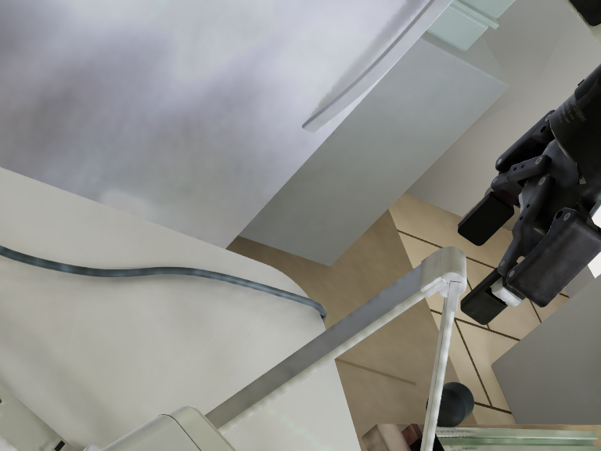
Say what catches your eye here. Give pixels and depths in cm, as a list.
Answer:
- white desk lamp [394, 298]: 74.6 cm

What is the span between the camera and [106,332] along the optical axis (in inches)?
41.91

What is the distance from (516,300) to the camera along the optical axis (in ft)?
2.186

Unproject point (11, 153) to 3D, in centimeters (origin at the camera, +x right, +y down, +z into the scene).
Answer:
(-50.3, -12.5, 188.4)

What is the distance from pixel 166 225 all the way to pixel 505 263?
1.481m

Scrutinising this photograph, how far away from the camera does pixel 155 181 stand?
2.003 m

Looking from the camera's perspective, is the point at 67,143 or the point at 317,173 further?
the point at 317,173

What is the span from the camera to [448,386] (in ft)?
4.358

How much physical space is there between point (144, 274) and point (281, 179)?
939mm

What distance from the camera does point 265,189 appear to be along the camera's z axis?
207.7cm

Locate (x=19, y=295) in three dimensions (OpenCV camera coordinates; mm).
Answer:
(-265, 66, 1021)

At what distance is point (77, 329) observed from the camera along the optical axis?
40.97 inches

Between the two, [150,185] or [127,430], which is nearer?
[127,430]

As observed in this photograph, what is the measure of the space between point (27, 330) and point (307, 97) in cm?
102.3

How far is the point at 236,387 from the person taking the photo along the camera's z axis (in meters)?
1.134

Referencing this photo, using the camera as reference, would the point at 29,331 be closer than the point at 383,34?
Yes

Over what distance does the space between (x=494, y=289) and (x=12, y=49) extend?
124.7 centimetres

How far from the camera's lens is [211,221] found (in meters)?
2.112
